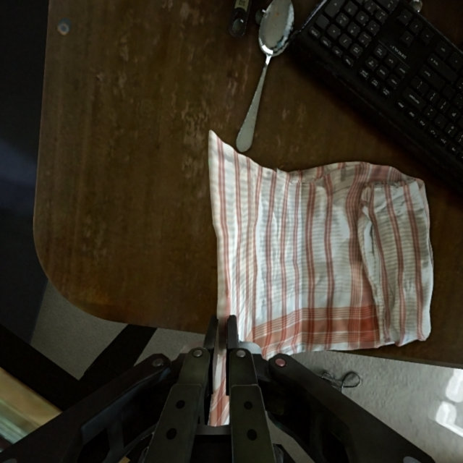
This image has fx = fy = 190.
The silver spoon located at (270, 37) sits 27.1 cm from the camera.
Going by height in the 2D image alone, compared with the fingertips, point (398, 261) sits higher.
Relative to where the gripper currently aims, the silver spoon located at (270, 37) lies 6.0 cm to the right and 32.8 cm up.
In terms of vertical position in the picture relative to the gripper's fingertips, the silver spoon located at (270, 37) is further up.
